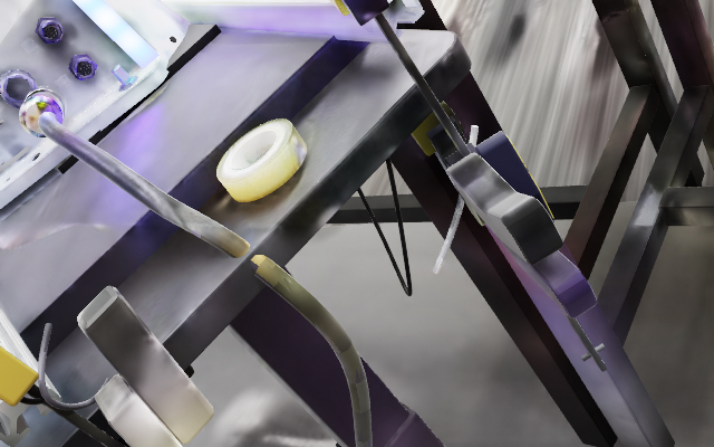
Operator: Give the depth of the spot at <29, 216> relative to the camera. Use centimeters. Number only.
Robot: 47.4
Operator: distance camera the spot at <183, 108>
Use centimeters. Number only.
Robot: 46.6
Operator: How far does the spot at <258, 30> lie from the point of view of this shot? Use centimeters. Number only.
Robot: 49.8
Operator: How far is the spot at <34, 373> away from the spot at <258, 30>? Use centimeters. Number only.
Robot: 29.5
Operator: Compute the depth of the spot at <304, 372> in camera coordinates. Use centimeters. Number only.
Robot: 69.9
